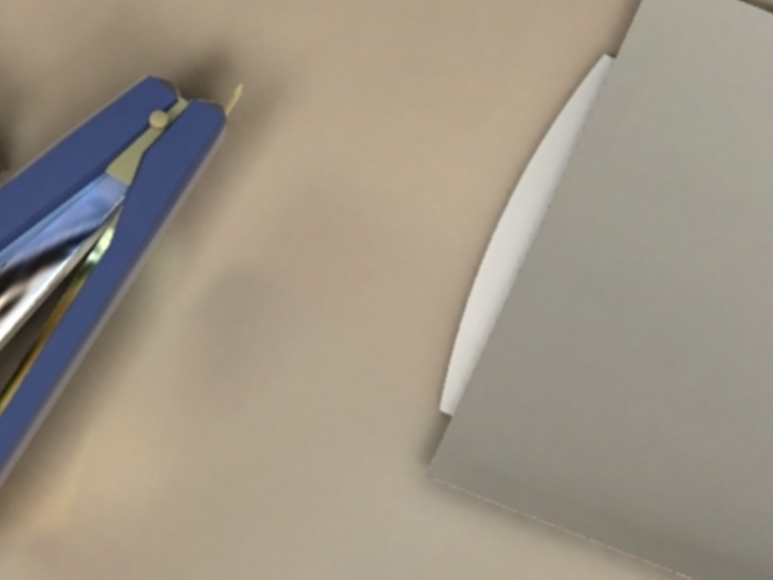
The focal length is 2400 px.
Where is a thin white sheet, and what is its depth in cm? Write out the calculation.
Location: (529, 201)
Endpoints: (443, 390), (587, 75)
Size in pixels = sqrt((587 - 443)**2 + (390 - 75)**2) = 346 px
Real size ~ 8.4 cm
Depth = focal length * real size / size in pixels = 2400 * 8.4 / 346 = 58.3 cm
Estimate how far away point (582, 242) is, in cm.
55.1
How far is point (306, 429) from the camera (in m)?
0.536
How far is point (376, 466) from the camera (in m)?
0.535
